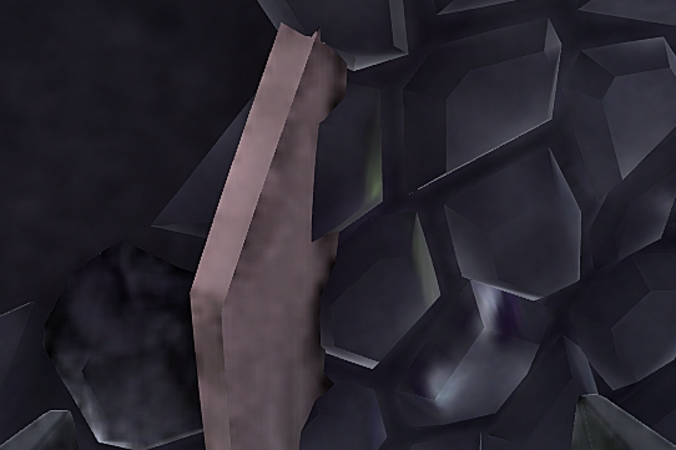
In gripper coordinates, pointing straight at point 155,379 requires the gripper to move down.
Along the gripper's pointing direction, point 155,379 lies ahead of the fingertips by 4.5 cm.
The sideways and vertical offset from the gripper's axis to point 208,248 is 2.1 cm to the left and 0.5 cm up.
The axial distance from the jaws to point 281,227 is 4.8 cm.
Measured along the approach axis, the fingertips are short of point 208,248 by 4.2 cm.
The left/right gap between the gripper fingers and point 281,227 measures 0.8 cm to the left.
